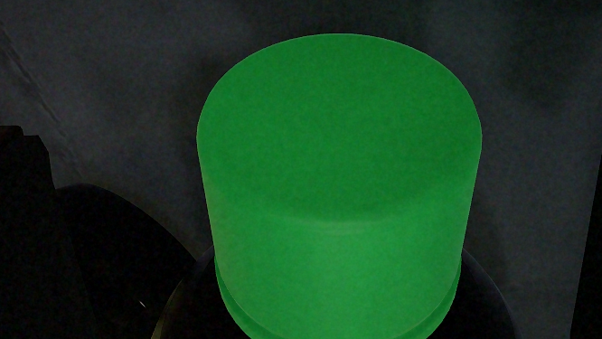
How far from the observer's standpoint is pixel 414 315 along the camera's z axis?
7.1cm

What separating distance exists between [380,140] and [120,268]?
0.408 ft

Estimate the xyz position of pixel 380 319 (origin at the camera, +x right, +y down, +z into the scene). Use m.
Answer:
(0.008, 0.015, 0.068)

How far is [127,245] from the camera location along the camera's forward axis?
0.175 metres

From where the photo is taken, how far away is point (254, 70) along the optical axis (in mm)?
71

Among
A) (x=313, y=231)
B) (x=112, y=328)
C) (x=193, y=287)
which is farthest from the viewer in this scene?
(x=112, y=328)

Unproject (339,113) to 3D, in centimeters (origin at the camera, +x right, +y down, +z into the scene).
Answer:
(0.4, -0.6, 6.6)

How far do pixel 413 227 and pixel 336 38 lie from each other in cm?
2.6

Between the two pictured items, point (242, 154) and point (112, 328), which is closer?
point (242, 154)

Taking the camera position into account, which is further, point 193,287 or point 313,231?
point 193,287

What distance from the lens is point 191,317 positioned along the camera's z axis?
0.093 m

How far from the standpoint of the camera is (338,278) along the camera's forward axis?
0.205 feet

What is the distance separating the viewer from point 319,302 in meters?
0.066

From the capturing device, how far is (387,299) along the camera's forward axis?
66mm

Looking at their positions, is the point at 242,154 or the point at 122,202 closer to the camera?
the point at 242,154

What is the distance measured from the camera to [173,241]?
0.601 feet

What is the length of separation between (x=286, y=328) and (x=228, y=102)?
0.024 meters

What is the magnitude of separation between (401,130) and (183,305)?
0.048m

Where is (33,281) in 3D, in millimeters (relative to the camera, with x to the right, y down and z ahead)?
(-24, 10, 60)

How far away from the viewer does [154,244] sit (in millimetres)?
178

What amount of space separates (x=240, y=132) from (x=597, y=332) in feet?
0.130

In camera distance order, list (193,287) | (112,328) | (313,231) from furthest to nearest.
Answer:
(112,328)
(193,287)
(313,231)
